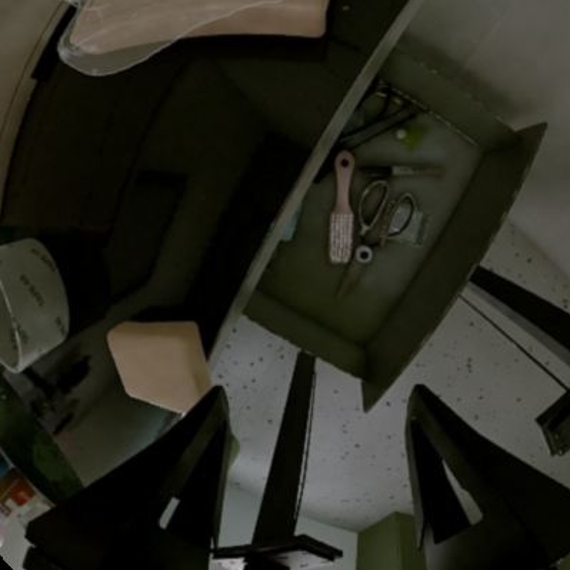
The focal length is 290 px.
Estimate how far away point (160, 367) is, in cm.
11.6
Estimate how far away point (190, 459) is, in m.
0.061
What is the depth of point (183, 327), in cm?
12.1
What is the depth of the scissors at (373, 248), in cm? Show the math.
Physical size ≈ 17.5 cm
Endpoints: (338, 293), (414, 199)
Size in the image = √((414 - 338)² + (293 - 199)²) = 121 px
Distance from the camera = focal length · physical size / size in the image = 290 · 17.5 / 121 = 41.9 cm
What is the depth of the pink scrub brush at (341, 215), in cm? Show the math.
Physical size ≈ 15.7 cm
Endpoints: (341, 153), (341, 264)
Size in the image = 264 - 153 = 111 px
Distance from the camera = focal length · physical size / size in the image = 290 · 15.7 / 111 = 41.0 cm
